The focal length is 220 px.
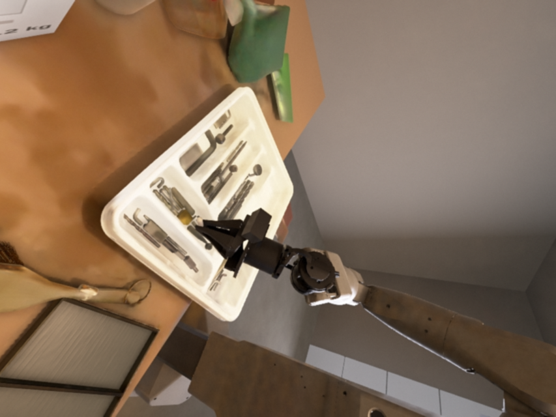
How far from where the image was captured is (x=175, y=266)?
1.134 ft

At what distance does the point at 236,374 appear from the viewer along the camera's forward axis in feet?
1.962

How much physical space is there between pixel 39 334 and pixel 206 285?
215 mm

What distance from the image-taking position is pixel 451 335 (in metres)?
0.520

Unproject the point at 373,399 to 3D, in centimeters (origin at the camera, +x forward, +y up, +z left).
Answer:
(42.3, -35.8, -17.7)

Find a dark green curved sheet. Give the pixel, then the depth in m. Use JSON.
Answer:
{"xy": [261, 30], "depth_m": 0.487}

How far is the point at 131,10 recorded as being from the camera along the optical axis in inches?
11.84

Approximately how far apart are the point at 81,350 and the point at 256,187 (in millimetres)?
431

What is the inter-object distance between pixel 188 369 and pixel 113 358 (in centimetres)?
48.4

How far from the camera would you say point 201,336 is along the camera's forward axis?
2.392 feet

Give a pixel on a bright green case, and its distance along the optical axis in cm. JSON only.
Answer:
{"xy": [285, 88], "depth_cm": 68.2}

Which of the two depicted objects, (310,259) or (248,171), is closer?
(310,259)

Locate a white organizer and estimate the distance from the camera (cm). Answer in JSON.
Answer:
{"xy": [249, 116], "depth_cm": 51.8}

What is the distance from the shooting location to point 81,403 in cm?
26.7

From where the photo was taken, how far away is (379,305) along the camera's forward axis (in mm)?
677

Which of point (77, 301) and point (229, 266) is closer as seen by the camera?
point (77, 301)

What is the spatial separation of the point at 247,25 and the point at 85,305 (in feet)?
1.962

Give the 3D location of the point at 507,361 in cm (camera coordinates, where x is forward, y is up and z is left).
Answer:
(44.9, -29.6, -44.3)

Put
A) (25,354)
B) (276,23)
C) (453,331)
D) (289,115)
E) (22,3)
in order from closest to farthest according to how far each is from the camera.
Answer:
(22,3), (25,354), (276,23), (453,331), (289,115)

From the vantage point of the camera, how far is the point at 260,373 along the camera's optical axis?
0.577 metres
